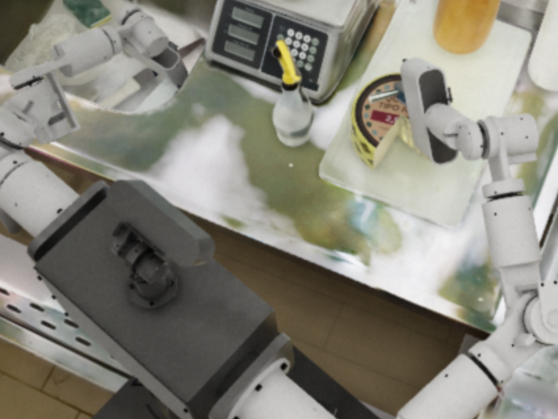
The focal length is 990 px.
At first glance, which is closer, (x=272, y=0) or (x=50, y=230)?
(x=50, y=230)

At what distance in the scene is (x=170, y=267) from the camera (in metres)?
1.41

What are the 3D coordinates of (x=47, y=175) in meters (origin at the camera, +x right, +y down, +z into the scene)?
(-0.358, -0.053, 1.554)

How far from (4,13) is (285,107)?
0.81 metres

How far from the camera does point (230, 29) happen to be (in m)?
2.10

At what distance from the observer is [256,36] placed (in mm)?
2078

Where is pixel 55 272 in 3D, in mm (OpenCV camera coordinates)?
(-314, 89, 1417)

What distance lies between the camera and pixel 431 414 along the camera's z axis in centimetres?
129.0

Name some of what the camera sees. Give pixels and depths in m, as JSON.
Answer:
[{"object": "orange brown cylinder", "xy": [466, 11], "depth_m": 1.976}, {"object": "white upright roll", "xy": [554, 62], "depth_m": 1.997}]

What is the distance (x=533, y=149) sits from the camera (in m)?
1.42

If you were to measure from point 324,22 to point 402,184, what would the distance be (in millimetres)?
365

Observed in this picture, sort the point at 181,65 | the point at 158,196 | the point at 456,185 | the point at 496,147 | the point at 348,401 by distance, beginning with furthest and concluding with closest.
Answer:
the point at 348,401
the point at 181,65
the point at 456,185
the point at 496,147
the point at 158,196

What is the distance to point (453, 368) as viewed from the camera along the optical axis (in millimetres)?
1315

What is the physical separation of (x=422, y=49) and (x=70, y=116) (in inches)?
29.99

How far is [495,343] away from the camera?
4.360ft

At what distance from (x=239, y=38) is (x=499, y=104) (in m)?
0.57

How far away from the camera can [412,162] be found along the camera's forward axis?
2020 millimetres

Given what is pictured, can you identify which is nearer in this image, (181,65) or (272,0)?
(272,0)
